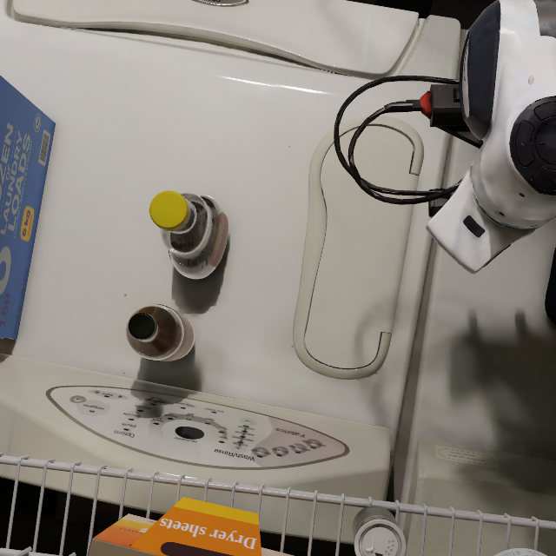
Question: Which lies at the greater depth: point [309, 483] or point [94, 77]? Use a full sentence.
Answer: Between point [309, 483] and point [94, 77], the more distant from the lens is point [94, 77].

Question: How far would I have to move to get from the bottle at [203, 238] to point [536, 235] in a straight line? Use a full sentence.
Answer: Measured in 3D, the distance from the bottle at [203, 238] to point [536, 235] is 42 cm.

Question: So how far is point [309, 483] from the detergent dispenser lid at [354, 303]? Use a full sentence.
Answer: Going straight from point [309, 483] to the detergent dispenser lid at [354, 303] covers 24 cm.

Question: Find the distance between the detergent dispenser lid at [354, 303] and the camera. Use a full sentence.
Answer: The detergent dispenser lid at [354, 303] appears at a camera distance of 121 cm.

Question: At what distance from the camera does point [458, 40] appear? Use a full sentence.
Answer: Point [458, 40] appears at a camera distance of 130 cm.

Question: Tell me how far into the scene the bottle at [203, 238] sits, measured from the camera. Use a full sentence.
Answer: Looking through the camera, the bottle at [203, 238] is about 109 cm away.

